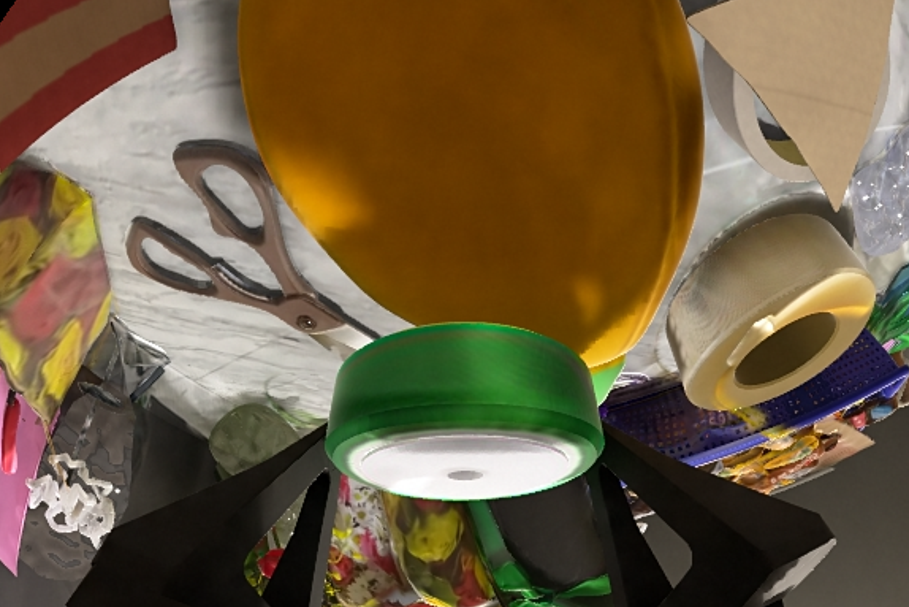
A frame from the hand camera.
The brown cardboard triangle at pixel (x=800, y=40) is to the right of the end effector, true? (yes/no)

Yes.

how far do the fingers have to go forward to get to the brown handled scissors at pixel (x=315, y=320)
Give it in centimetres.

10.4 cm.

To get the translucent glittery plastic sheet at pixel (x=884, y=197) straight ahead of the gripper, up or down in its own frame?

Up.

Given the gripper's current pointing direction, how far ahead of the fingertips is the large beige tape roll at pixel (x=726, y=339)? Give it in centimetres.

5.3 cm.

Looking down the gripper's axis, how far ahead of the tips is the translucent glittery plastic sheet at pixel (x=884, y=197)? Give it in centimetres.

4.2 cm.

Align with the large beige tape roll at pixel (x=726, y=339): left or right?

Right.

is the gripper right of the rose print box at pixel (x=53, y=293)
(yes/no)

Yes.

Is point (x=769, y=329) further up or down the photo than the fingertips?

Up.

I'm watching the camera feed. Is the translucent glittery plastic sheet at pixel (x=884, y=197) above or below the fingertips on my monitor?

Above.

